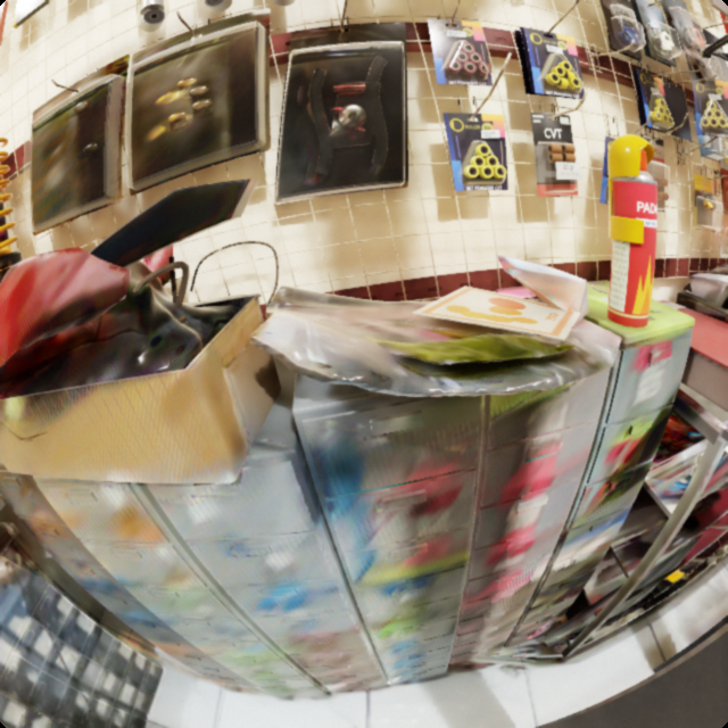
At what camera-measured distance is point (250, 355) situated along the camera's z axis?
0.33 metres

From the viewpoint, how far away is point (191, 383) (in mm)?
229

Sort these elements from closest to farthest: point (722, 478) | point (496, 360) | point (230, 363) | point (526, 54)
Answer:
point (496, 360)
point (230, 363)
point (526, 54)
point (722, 478)

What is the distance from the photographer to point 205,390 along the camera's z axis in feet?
0.80

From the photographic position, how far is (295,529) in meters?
0.34

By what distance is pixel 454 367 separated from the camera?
10.66 inches

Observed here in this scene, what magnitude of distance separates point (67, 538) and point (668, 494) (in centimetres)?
102.7

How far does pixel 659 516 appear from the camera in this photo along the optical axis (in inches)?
23.41

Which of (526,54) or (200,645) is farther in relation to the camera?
(200,645)

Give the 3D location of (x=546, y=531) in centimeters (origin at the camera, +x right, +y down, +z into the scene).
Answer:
(28.3, 26.0, 45.3)

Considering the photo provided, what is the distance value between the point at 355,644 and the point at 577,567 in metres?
0.47

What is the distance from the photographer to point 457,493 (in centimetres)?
35.0

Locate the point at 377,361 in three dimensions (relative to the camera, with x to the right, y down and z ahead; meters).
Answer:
(0.010, -0.002, 0.264)

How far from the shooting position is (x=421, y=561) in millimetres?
401

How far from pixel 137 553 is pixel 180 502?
0.14m

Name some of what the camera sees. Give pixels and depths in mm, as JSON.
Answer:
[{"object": "large black blister pack", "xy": [340, 154], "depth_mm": 379}, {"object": "large dark pack", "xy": [71, 137], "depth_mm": 282}]

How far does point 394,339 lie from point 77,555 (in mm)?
613

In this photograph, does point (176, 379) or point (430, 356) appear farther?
point (430, 356)
